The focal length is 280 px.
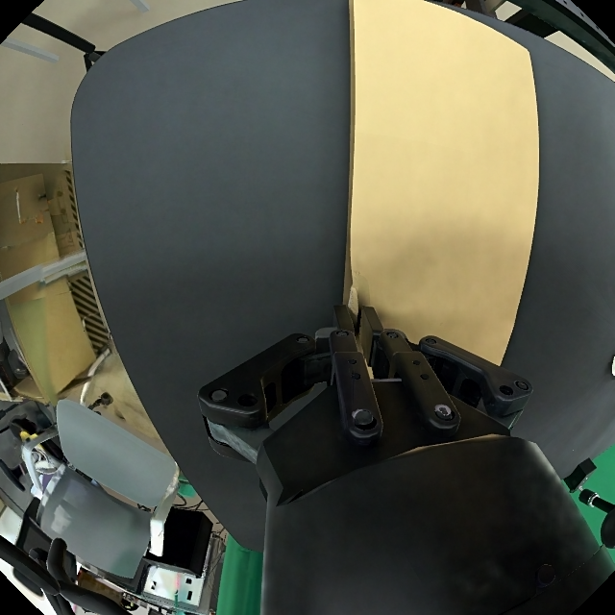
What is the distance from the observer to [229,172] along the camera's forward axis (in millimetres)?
151

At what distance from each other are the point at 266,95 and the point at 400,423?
0.180 metres

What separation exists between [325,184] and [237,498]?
1.116 feet

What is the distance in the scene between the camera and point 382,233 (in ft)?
0.497

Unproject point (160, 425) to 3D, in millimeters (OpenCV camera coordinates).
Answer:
(-142, 114, 228)

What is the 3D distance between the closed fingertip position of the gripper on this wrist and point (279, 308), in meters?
0.049

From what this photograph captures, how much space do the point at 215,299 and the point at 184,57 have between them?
0.172 m

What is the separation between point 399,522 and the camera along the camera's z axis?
0.029 meters

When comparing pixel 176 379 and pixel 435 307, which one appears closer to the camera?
pixel 435 307

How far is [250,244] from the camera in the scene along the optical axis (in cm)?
16.8

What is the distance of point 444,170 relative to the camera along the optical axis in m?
0.135

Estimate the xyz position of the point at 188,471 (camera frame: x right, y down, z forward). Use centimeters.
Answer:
(-13.3, 18.4, 25.6)

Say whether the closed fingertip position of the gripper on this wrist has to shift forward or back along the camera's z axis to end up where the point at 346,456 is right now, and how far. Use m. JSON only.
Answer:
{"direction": "back", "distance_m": 0.106}

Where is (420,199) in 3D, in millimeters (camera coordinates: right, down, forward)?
(65, -62, 143)

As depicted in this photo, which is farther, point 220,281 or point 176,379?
point 176,379

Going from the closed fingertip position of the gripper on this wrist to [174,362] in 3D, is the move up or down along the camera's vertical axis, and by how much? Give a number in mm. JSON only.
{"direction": "down", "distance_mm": 36}

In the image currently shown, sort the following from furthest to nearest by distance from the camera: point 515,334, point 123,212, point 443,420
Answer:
point 515,334 → point 123,212 → point 443,420

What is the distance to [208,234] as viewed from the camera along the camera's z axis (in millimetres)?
165

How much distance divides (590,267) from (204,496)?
0.503 m

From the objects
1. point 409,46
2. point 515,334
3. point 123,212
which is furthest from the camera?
point 515,334

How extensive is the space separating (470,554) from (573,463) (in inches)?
26.13

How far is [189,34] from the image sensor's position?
0.360ft

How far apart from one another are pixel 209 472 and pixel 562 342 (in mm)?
401

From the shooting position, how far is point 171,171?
0.148 m

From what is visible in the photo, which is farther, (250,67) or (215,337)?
(215,337)

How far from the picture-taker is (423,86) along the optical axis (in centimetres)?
11.5

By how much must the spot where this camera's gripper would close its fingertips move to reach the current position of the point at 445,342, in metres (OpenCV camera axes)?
(0.037, 0.009, -0.052)
